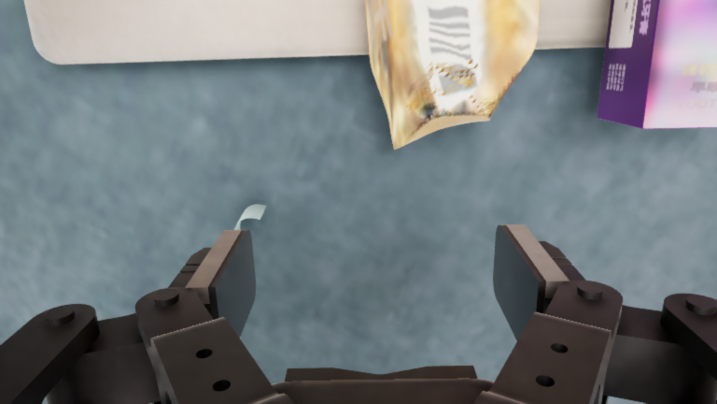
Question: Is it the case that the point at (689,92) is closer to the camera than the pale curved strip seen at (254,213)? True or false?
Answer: True

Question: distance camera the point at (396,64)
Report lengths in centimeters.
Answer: 19.0 centimeters

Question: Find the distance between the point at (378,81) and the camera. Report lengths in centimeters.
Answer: 21.5 centimeters

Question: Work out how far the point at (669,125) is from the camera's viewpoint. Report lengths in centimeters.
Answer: 18.9 centimeters

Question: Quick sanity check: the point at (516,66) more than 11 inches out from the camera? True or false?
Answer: False

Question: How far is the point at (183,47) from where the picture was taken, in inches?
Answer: 8.6 inches

